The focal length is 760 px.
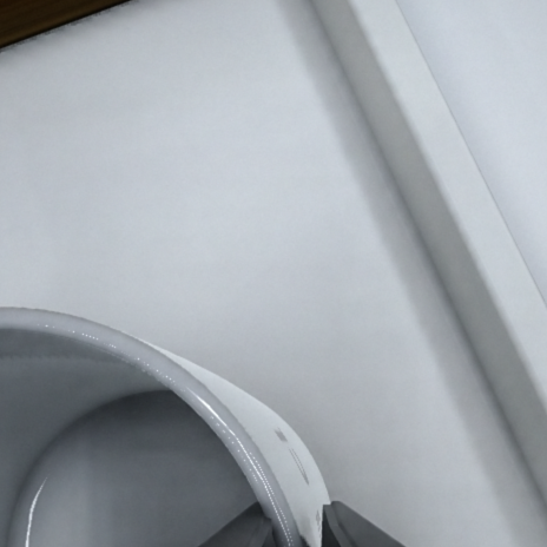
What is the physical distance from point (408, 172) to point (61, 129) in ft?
0.329

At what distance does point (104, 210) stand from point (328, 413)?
0.085 m

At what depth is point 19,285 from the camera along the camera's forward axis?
21.3cm

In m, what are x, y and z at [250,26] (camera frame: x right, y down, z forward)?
(-0.007, -0.073, 0.230)

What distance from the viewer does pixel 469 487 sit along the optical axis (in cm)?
19.9

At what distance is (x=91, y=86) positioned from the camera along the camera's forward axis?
0.742 feet

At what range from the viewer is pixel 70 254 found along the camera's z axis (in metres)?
0.215

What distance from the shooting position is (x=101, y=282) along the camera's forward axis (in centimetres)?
21.3

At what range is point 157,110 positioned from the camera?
0.224 meters

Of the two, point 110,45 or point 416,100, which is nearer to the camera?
point 416,100

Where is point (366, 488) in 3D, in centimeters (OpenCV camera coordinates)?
(2.5, 5.7, 20.0)

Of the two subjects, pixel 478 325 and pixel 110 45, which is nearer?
pixel 478 325

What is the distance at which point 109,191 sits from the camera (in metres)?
0.219

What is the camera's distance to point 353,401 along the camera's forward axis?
8.05 inches

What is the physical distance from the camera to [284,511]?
0.293ft

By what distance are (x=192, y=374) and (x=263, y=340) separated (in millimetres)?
113

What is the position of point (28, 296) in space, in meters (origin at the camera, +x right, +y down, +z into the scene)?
(-0.068, 0.006, 0.212)

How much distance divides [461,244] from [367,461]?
2.47 inches

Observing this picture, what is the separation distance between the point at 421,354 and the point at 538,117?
0.271 ft

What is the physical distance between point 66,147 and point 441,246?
110 millimetres

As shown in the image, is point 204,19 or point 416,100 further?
point 204,19
